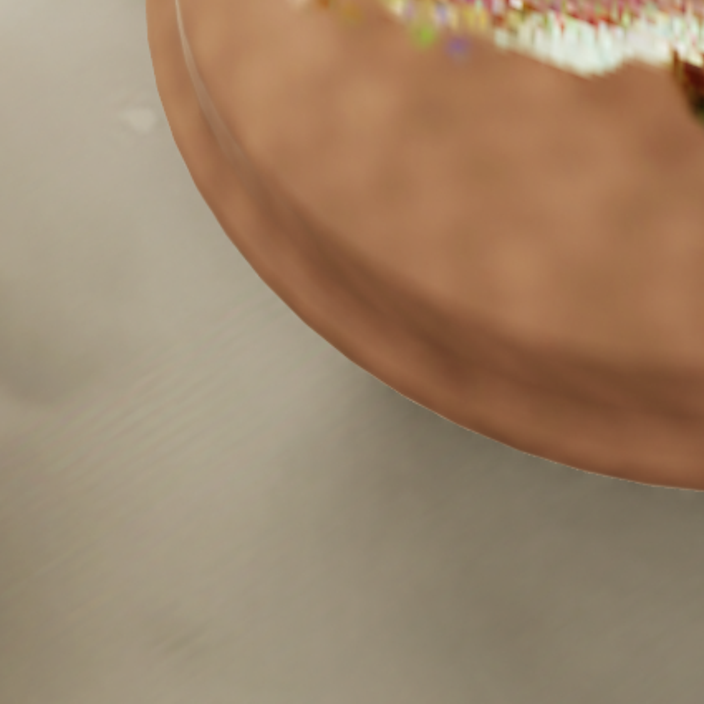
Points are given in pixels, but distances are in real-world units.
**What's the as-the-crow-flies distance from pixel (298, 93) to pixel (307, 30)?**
about 8 millimeters

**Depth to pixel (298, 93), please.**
about 308 millimeters

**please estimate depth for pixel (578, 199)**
about 296 millimeters

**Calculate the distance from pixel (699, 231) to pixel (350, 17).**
about 47 millimeters

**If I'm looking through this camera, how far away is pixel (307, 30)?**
about 310 millimeters

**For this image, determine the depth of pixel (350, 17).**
about 309 millimeters

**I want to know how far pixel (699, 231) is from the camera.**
about 293 millimeters

